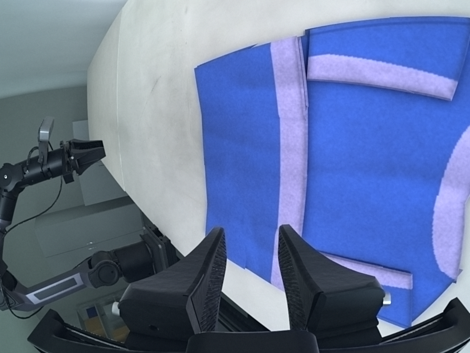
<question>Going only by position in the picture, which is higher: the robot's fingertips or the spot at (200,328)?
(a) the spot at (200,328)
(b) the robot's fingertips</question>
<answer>b</answer>
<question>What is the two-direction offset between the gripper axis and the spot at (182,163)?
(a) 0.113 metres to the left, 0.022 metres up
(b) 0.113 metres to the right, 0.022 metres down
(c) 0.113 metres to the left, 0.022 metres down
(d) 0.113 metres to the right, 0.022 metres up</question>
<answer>c</answer>
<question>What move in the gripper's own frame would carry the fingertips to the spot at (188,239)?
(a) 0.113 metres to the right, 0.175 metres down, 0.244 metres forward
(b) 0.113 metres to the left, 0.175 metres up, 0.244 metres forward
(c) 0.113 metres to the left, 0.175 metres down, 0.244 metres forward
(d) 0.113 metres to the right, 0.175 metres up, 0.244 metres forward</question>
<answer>c</answer>
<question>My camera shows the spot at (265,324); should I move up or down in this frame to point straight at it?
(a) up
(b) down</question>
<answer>b</answer>
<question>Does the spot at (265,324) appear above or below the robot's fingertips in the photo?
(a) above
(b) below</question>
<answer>b</answer>
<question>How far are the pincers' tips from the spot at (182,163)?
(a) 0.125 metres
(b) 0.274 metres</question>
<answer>b</answer>
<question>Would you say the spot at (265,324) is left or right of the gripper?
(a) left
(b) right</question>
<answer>b</answer>
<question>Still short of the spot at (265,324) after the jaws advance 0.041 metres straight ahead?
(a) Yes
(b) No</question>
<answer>a</answer>
